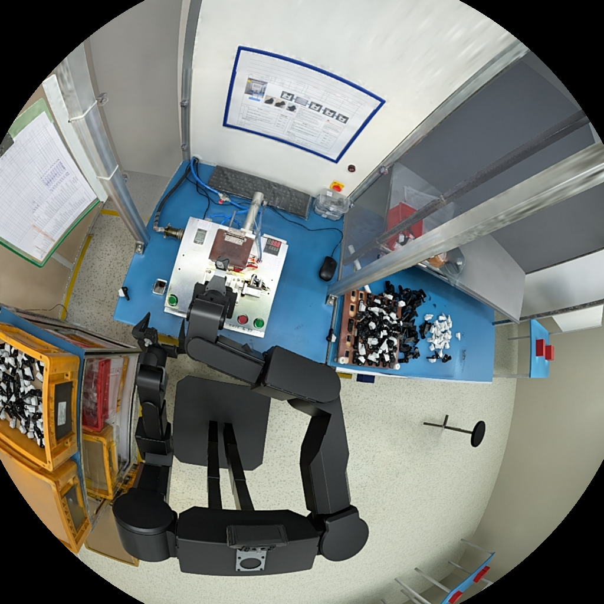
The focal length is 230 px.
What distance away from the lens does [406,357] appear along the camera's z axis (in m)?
1.02

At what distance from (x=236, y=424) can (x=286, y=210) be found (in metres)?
1.27

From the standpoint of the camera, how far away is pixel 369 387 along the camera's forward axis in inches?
77.24

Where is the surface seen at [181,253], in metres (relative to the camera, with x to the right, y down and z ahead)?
(-0.361, -0.146, 0.632)

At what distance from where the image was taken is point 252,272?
2.291ft

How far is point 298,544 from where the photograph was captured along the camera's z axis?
264mm

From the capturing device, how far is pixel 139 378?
0.42 metres

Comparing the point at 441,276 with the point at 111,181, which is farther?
the point at 441,276

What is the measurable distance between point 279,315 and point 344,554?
771mm

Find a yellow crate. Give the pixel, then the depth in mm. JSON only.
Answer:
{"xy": [58, 403], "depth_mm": 406}

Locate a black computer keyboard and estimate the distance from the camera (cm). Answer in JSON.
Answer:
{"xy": [239, 187], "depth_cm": 88.1}

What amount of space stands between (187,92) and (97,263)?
1548mm

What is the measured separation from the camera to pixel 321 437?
0.42 meters

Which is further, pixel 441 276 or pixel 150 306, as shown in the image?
pixel 441 276

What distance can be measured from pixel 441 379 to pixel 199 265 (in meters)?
1.31

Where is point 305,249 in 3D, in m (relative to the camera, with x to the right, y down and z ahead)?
(0.016, -0.216, 0.954)

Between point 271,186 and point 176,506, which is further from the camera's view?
point 176,506

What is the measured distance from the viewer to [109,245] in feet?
4.58

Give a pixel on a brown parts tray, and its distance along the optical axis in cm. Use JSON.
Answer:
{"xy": [342, 359], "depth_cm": 85.4}

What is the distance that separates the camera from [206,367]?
1536 millimetres
